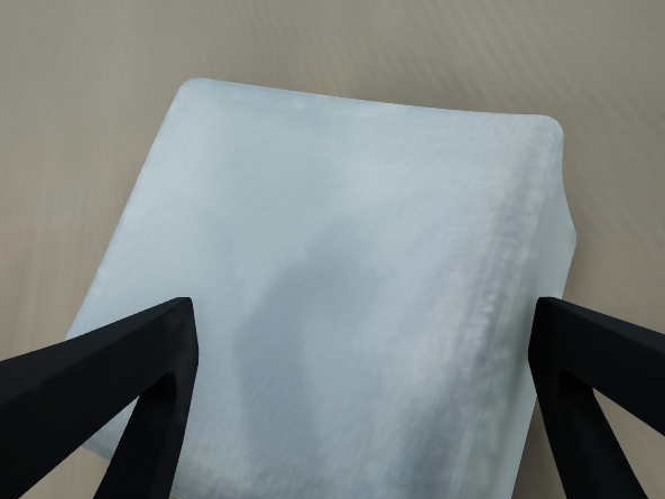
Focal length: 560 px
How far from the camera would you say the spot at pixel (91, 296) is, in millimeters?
136 millimeters from the camera.
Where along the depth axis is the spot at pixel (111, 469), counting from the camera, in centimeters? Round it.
Roughly 9 centimeters from the viewpoint.
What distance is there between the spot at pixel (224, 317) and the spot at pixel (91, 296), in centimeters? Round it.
4 centimeters or so.
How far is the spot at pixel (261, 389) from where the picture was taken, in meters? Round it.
The camera is 0.11 meters from the spot at pixel (261, 389).
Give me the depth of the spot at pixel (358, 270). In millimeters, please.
Estimated at 109 millimeters.
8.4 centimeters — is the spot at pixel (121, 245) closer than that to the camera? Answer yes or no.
No.
